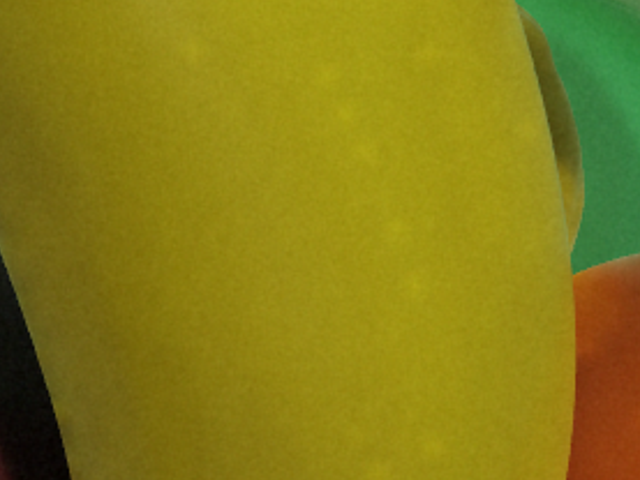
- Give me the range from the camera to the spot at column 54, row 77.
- about 0.075 m
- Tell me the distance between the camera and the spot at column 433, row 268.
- about 0.084 m
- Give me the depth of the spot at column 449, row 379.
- about 0.087 m
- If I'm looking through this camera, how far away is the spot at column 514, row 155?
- about 0.089 m
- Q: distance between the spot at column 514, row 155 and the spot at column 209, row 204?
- about 0.021 m
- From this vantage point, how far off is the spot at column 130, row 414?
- about 0.088 m
